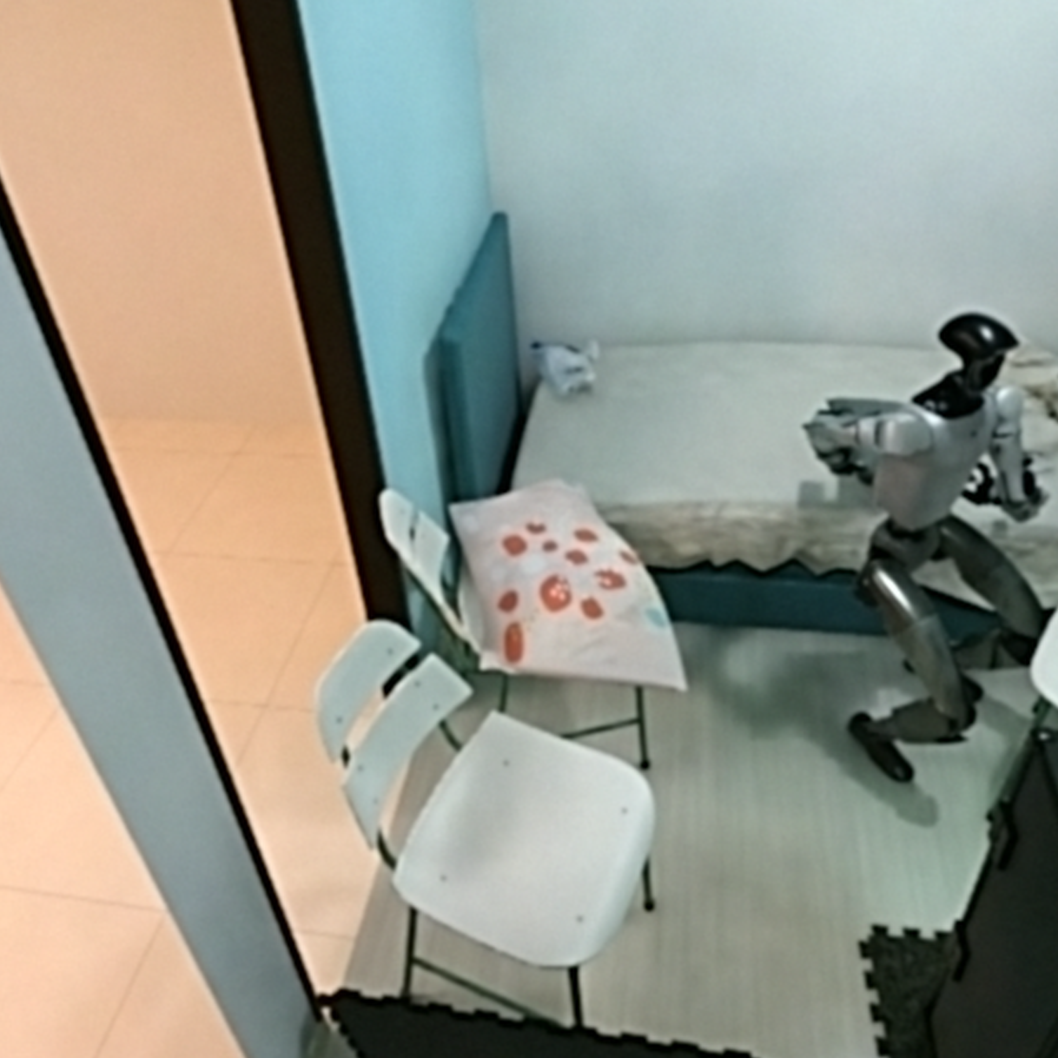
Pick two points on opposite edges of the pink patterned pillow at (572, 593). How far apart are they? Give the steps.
Real span ≈ 39.7 cm
Opposite edges: (480, 612), (649, 578)
Span in pixels = √((649 - 480)² + (612 - 578)²) = 172 px
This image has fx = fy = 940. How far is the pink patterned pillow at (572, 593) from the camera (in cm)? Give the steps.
Depth = focal length · real span / span in pixels = 940 · 39.7 / 172 = 217.0 cm
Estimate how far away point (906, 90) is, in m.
2.702
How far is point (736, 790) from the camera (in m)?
2.276
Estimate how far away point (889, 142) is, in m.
2.790
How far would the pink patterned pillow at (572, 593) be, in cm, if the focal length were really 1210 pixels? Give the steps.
Depth = focal length · real span / span in pixels = 1210 · 39.7 / 172 = 279.3 cm
